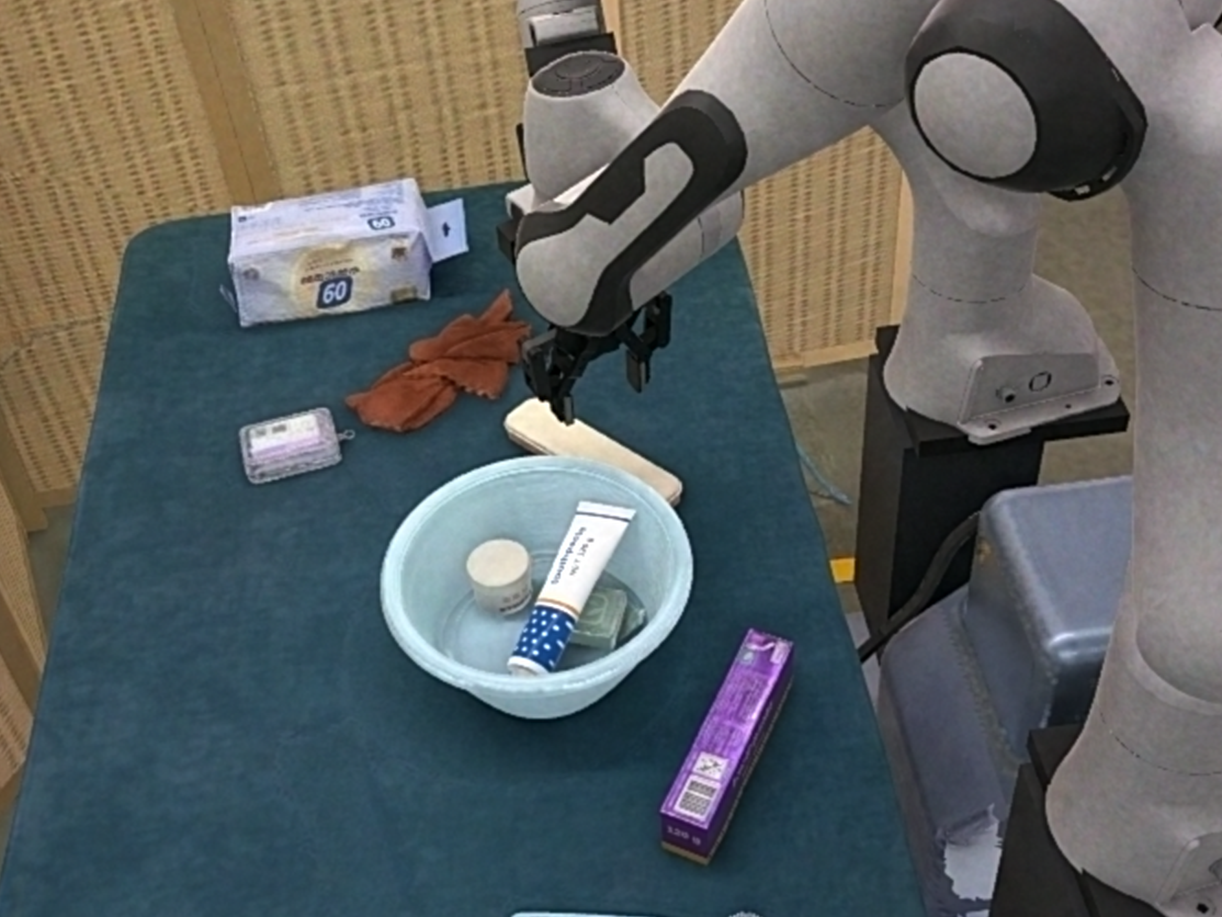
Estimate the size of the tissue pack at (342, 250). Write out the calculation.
True size: about 25.4 cm
Edges: (229, 269), (466, 231)
Apparent size = sqrt((466 - 229)^2 + (269 - 231)^2) = 240 px
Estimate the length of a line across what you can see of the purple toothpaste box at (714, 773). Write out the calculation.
True size: about 19.2 cm
Edges: (677, 852), (780, 639)
Apparent size = sqrt((780 - 677)^2 + (852 - 639)^2) = 237 px
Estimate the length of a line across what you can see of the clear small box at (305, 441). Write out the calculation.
True size: about 10.8 cm
Edges: (242, 457), (350, 430)
Apparent size = sqrt((350 - 242)^2 + (457 - 430)^2) = 111 px
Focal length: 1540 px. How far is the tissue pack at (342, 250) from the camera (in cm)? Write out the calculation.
Distance from the camera = focal length * true size / apparent size = 1540 * 25.4 / 240 = 163.0 cm
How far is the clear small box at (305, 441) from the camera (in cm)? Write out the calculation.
Distance from the camera = focal length * true size / apparent size = 1540 * 10.8 / 111 = 149.8 cm
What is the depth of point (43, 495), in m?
2.518
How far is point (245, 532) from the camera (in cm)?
144.0
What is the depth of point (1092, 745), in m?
1.076
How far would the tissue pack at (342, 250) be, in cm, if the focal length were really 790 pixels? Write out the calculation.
Distance from the camera = focal length * true size / apparent size = 790 * 25.4 / 240 = 83.6 cm
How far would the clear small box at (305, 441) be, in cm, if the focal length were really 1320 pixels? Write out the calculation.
Distance from the camera = focal length * true size / apparent size = 1320 * 10.8 / 111 = 128.4 cm
